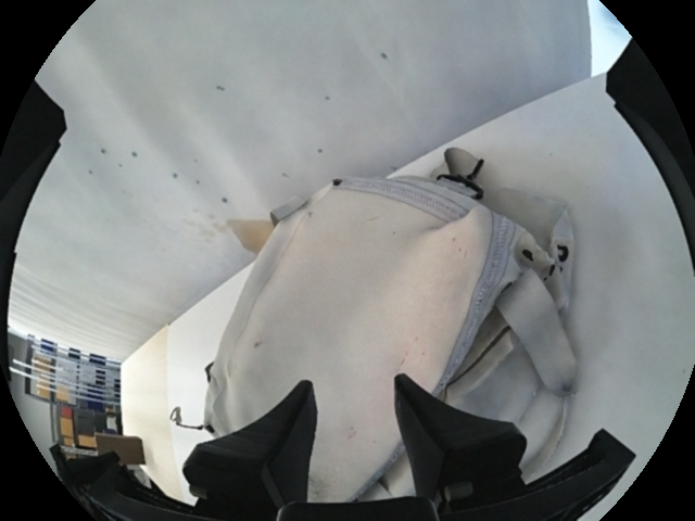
With respect to the gripper tips, the lateral displacement of pixel (276, 99) is 4 inches left.
Measured from the camera, pixel (276, 99) is 11 inches away.
Pixel (263, 3) sits 14 inches from the gripper's fingertips.
Horizontally, pixel (367, 27) is offset from the gripper to the right.
